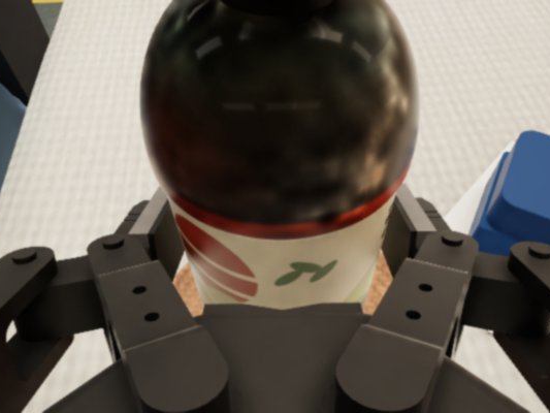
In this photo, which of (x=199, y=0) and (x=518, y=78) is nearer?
(x=199, y=0)

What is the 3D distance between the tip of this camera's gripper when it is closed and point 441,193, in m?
0.188

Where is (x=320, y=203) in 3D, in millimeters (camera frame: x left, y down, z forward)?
(-9, -1, 91)

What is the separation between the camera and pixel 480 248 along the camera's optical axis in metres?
0.265

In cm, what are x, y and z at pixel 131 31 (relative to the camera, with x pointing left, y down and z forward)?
(13.0, -15.8, 42.3)

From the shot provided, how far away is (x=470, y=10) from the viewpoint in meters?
0.435

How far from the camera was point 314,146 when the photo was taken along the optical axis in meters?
0.083

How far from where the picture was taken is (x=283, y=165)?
3.31 inches

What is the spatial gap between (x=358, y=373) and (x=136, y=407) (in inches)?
1.29

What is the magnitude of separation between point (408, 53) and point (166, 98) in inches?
1.91

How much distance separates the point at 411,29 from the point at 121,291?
40.6 cm

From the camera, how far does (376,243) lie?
0.406 feet

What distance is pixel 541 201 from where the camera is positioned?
0.234 meters

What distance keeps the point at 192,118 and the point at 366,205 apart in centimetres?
4.0

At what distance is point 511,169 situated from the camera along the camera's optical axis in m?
0.246

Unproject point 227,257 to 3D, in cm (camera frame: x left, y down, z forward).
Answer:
(1.1, 1.2, 11.1)

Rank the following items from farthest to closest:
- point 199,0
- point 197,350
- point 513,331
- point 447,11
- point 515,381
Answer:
point 447,11 > point 515,381 > point 513,331 > point 199,0 > point 197,350

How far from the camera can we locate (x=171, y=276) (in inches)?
5.41

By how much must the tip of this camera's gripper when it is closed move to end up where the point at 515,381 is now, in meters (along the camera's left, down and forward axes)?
(-0.121, 0.088, 0.081)

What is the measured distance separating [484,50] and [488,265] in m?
0.351

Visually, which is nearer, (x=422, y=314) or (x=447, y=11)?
(x=422, y=314)

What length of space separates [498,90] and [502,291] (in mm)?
314

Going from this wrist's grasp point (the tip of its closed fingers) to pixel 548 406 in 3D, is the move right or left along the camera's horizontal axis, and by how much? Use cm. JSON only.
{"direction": "right", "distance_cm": 5.3}

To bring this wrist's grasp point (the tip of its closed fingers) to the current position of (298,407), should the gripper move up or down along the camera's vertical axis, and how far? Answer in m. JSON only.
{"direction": "down", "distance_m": 0.028}

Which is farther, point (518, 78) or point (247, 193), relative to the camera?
point (518, 78)

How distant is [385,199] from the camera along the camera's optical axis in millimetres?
102

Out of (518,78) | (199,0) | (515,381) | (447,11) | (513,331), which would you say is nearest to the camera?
(199,0)
